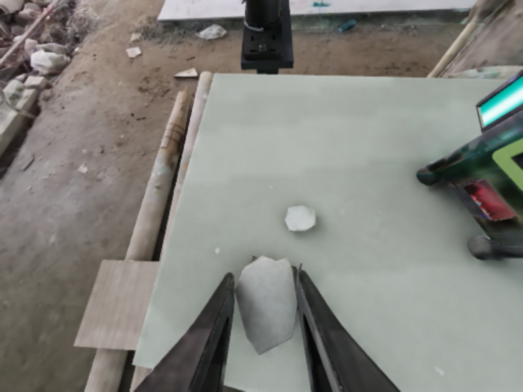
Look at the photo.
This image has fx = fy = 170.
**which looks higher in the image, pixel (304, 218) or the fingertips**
Pixel (304, 218).

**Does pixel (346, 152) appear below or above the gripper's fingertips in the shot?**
Above.

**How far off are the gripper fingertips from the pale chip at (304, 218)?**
5.6 centimetres.

